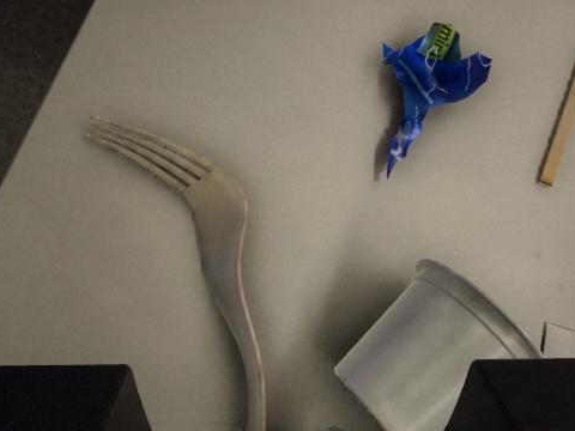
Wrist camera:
Operator: How much distance separates the camera from the blue crumpled wrapper at (428, 56)?
Robot: 20.6cm
Operator: In terms of depth, which comes first from the camera: the spot at (290, 413) or the spot at (168, 97)?
Robot: The spot at (290, 413)
Operator: Depth of the utensil at (221, 219) from the viewer?
Robot: 18.3cm
Operator: What's the distance from my viewpoint to the spot at (30, 269)?
Robot: 17.6cm
Operator: In the actual world, the blue crumpled wrapper at (428, 56) is how far from the utensil at (221, 219)?
Robot: 10.4cm
Operator: Report the depth value at the spot at (222, 316).
Robot: 17.9cm
Operator: How far is the spot at (168, 196) from me, looking through this camera?
Robot: 19.0cm
Operator: What's the depth of the spot at (70, 268) in this frame?
Robot: 17.8cm
